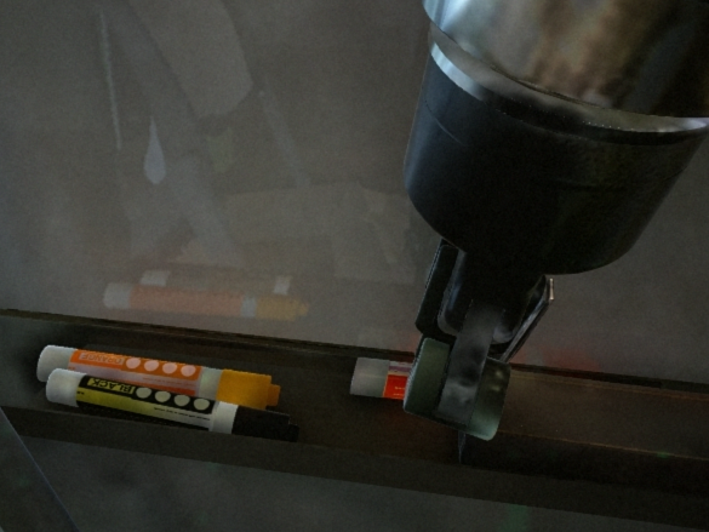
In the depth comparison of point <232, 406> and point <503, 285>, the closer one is point <503, 285>.
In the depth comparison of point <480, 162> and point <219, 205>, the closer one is point <480, 162>.
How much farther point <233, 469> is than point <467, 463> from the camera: 11.3 cm.
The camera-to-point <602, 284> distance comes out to 28.3 cm.
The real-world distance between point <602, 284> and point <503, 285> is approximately 13.8 cm.
